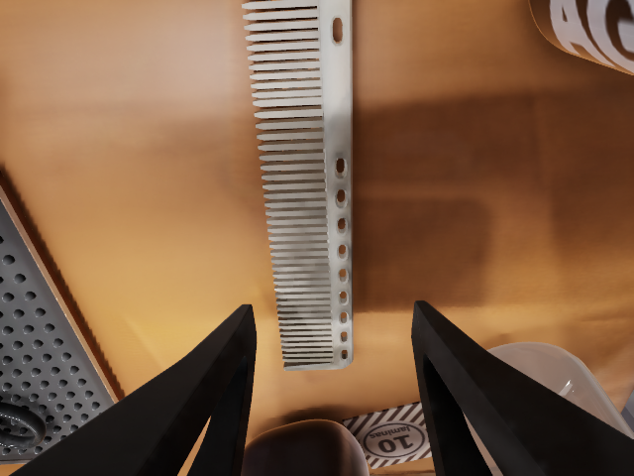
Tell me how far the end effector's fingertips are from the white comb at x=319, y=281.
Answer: 25mm
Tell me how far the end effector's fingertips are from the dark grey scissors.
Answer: 149mm
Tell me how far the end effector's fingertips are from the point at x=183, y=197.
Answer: 60mm
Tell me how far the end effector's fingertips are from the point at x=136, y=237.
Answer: 72mm
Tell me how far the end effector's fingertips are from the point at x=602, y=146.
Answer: 94mm
